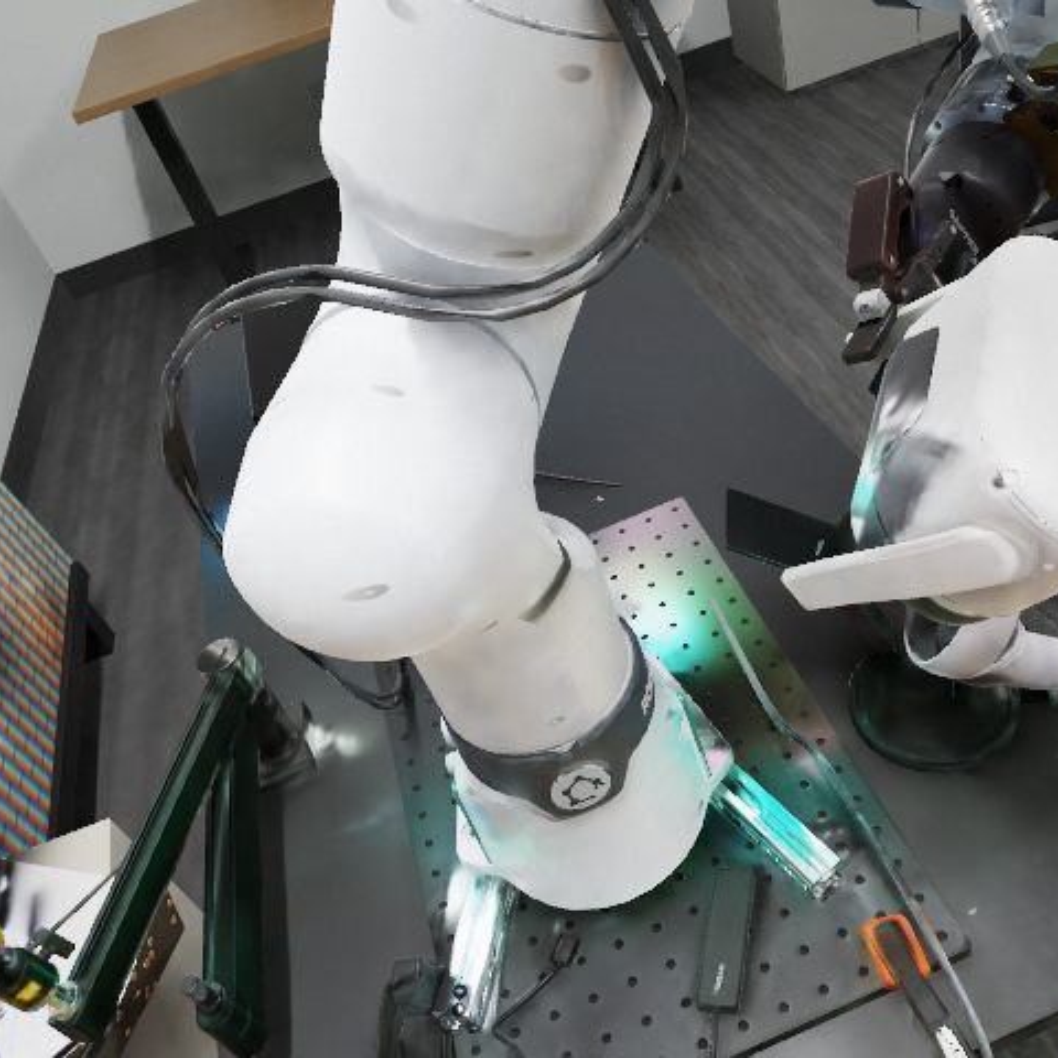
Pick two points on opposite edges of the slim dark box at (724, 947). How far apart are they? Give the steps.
Actual span ~ 8.7 cm
Edge pixels: (716, 1013), (734, 868)
Span in pixels = sqrt((734 - 716)**2 + (1013 - 868)**2) = 146 px
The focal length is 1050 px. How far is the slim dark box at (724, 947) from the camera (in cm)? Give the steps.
Distance = focal length * actual span / span in pixels = 1050 * 8.7 / 146 = 62.6 cm
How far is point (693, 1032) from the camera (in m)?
0.606
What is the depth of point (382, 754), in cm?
82.8
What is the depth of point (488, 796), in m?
0.604
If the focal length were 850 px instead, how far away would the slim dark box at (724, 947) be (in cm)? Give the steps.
Distance = focal length * actual span / span in pixels = 850 * 8.7 / 146 = 50.7 cm
